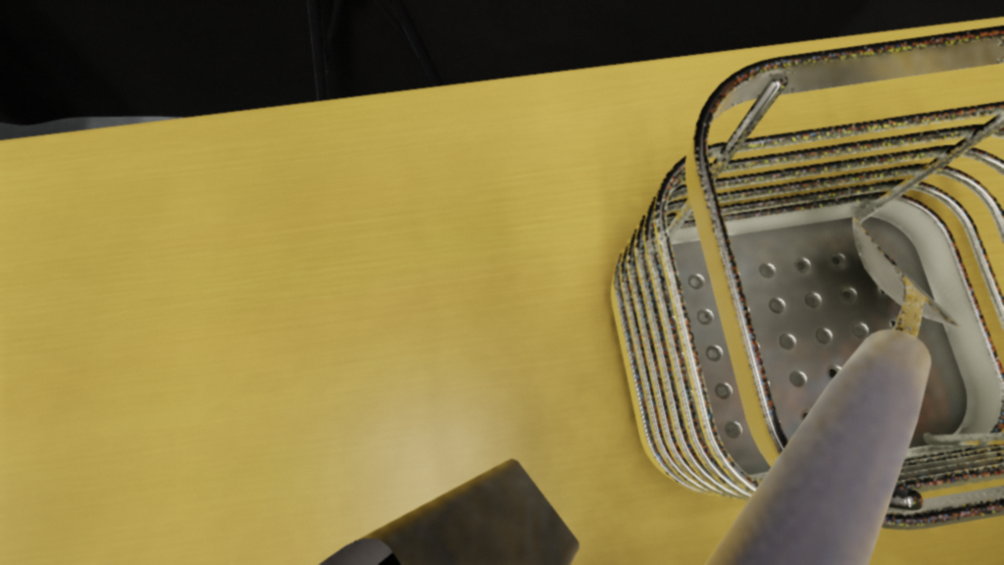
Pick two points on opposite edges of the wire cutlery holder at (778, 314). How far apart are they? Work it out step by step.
Physical size ≈ 10.4 cm
Edges: (613, 278), (995, 278)
Apparent size = 995 - 613 = 382 px
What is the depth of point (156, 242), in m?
0.207
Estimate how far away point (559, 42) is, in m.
0.686
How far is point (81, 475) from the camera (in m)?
0.188
